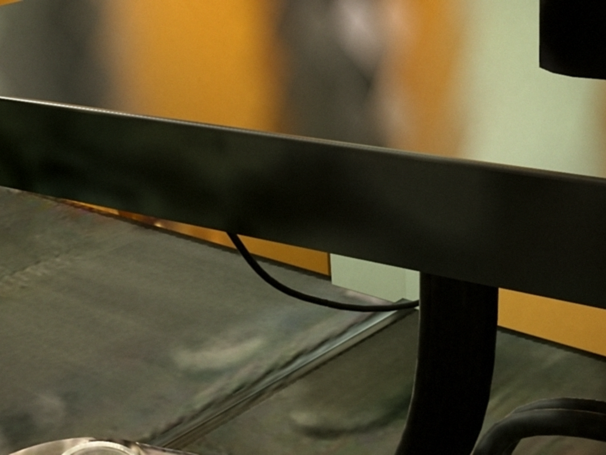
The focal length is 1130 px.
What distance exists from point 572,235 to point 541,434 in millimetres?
183

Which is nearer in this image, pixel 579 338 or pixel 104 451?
pixel 104 451

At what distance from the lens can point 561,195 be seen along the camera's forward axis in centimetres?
12.9

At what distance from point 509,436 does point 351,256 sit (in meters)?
0.17

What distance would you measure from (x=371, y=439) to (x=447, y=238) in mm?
1395

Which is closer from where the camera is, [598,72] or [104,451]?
[598,72]

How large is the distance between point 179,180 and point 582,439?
1393 millimetres

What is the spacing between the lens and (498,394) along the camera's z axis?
1.60 metres

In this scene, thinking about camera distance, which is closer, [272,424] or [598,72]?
[598,72]

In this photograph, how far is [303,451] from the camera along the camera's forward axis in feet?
4.88

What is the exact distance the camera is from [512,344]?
1.74 meters

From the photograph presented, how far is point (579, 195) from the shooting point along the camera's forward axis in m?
0.13

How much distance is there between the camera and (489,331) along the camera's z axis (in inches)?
11.11

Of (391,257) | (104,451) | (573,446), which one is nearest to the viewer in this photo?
(391,257)

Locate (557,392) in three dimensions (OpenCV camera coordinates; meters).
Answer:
(0.360, 0.233, 1.591)

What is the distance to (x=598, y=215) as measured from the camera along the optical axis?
12.7 cm

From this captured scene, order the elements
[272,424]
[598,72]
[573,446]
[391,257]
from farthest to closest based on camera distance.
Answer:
[272,424]
[573,446]
[598,72]
[391,257]

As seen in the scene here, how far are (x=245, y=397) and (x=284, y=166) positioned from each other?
1.48 meters

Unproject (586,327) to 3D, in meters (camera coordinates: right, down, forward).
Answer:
(0.419, 0.148, 1.662)

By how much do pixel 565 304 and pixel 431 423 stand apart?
1421 mm

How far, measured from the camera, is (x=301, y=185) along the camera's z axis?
0.15m

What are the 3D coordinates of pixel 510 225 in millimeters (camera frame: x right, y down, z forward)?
(25, 0, 134)

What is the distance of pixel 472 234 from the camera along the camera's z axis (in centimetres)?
13.8
